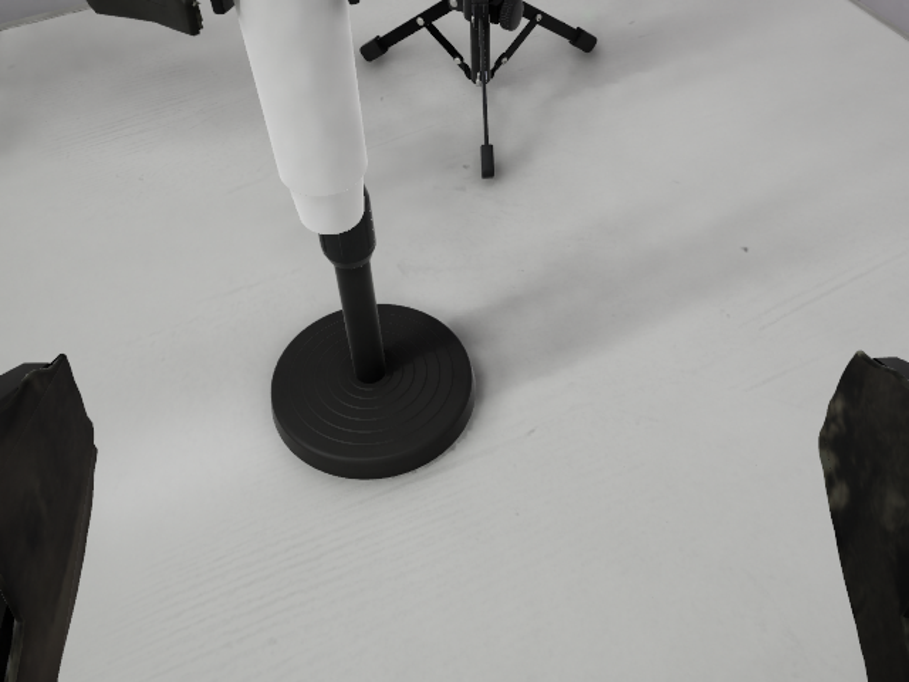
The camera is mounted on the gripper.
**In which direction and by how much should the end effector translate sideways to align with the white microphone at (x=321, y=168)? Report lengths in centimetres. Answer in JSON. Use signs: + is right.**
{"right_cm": -4.5}

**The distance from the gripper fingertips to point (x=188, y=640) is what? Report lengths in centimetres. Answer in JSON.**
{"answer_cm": 35.6}

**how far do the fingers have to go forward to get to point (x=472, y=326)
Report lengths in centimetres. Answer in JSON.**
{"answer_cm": 33.8}

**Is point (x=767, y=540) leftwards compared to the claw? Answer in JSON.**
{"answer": false}

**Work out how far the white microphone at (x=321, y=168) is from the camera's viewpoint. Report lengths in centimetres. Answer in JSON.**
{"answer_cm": 29.7}

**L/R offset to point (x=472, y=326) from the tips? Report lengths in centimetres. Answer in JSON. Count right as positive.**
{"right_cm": 1.0}

